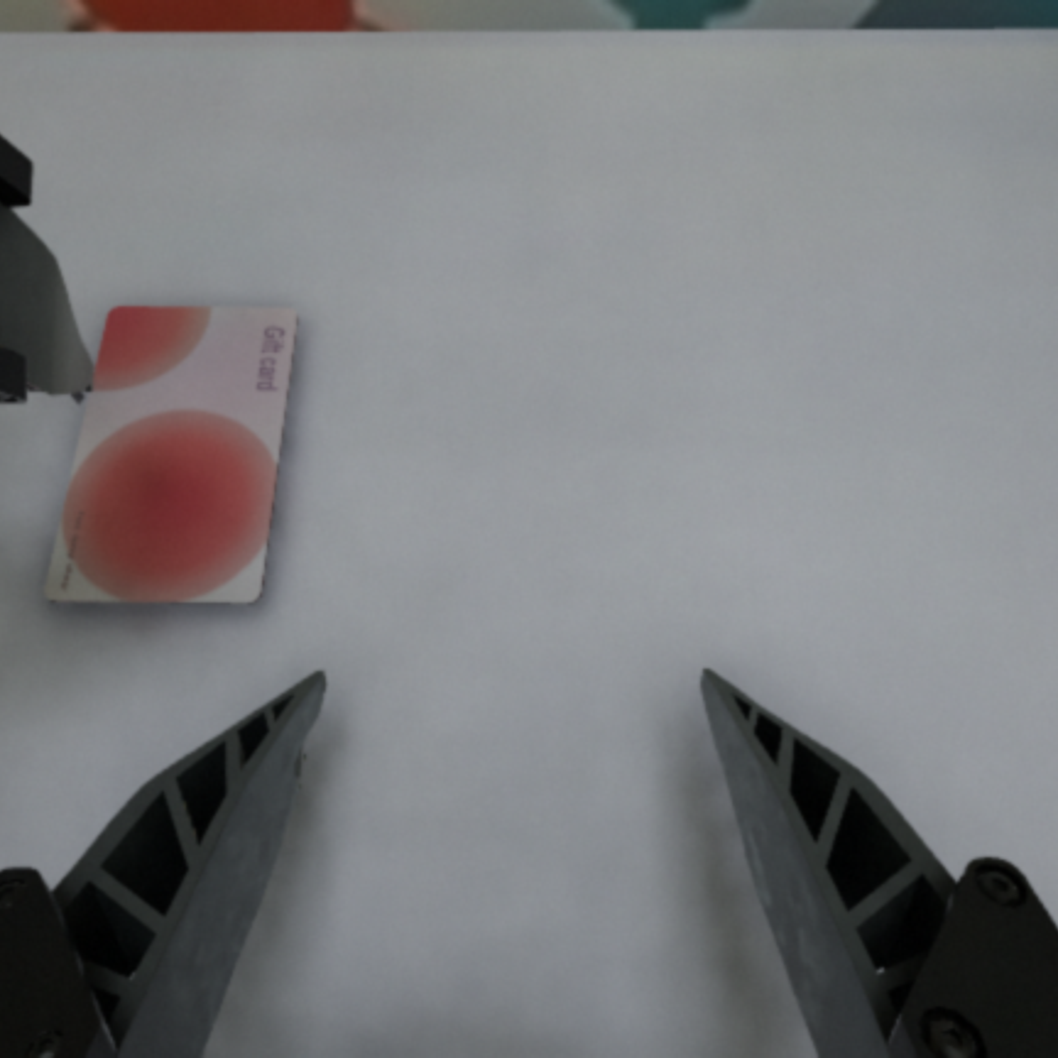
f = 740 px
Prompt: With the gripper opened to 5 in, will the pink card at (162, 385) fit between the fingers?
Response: yes

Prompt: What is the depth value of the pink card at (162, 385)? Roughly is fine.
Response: roughly 8 in

